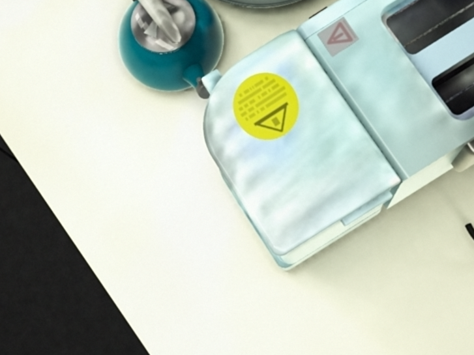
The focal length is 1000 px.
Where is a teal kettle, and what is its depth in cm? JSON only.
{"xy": [163, 71], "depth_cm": 110.9}
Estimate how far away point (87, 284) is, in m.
1.91
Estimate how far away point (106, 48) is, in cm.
117.9
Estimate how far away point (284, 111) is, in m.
0.92
